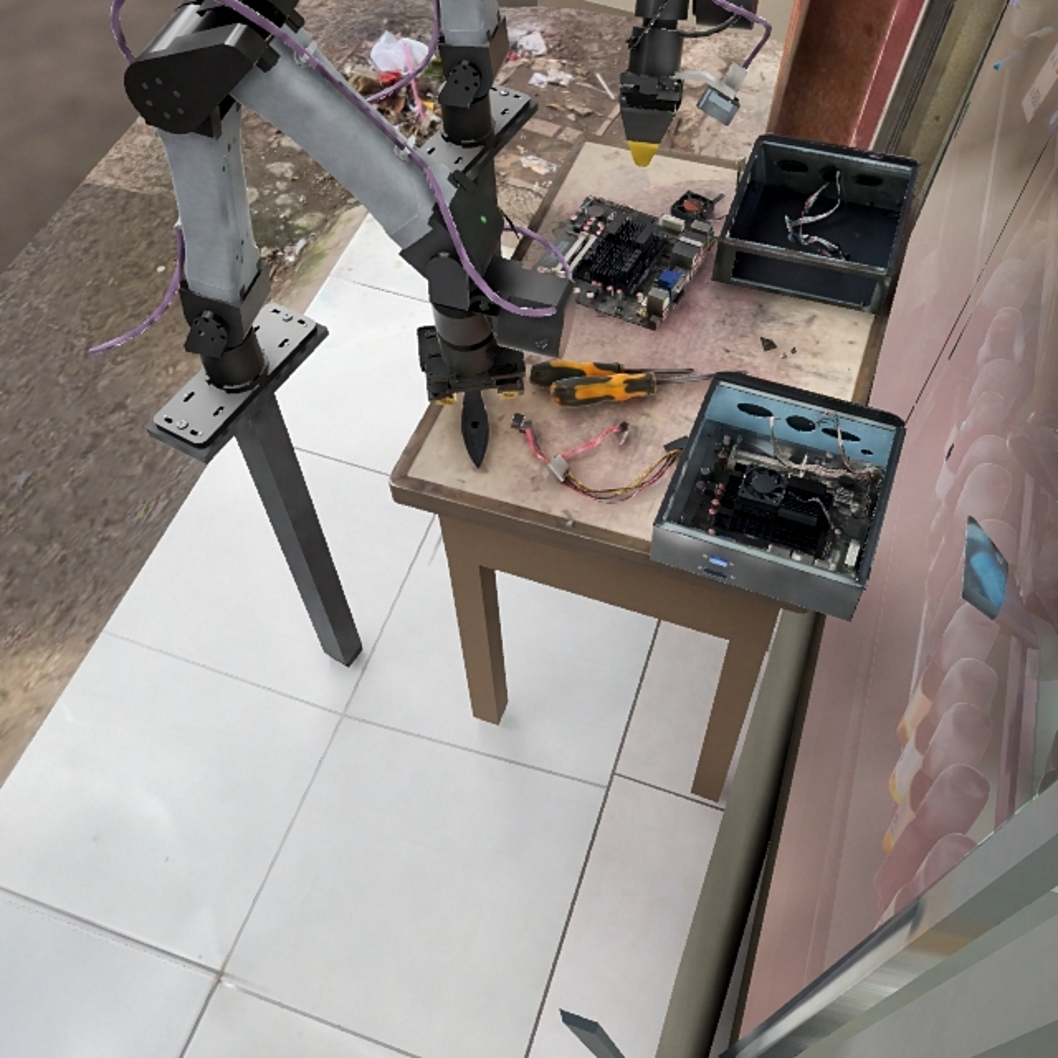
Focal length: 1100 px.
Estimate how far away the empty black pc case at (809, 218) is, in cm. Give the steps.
True size: about 18.8 cm
Edge pixels: (732, 202), (902, 237)
Apparent size = sqrt((902 - 732)^2 + (237 - 202)^2) = 174 px
Distance from the camera = focal length * true size / apparent size = 1100 * 18.8 / 174 = 118.9 cm
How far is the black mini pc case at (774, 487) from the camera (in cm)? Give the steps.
True size: about 19.1 cm
Edge pixels: (679, 457), (882, 521)
Apparent size = sqrt((882 - 679)^2 + (521 - 457)^2) = 213 px
Distance from the camera = focal length * true size / apparent size = 1100 * 19.1 / 213 = 98.6 cm
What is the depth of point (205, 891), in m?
1.49
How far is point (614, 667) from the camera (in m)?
1.70
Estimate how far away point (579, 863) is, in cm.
153.4
